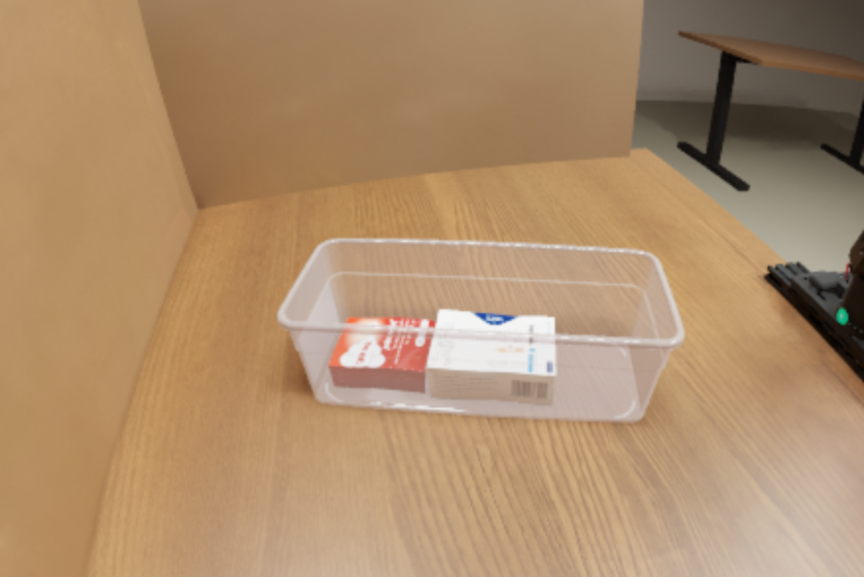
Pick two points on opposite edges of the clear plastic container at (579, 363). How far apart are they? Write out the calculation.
Real size ≈ 32.3 cm
Edge pixels: (277, 317), (682, 339)
Size in the image = √((682 − 277)² + (339 − 317)²) = 406 px
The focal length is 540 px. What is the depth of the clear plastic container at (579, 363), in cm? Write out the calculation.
Distance = focal length × real size ÷ size in the image = 540 × 32.3 ÷ 406 = 43.0 cm
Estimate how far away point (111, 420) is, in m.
0.42
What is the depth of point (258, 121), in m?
0.74
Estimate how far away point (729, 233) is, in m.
0.70
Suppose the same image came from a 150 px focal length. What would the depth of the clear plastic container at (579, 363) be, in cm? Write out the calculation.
Distance = focal length × real size ÷ size in the image = 150 × 32.3 ÷ 406 = 11.9 cm
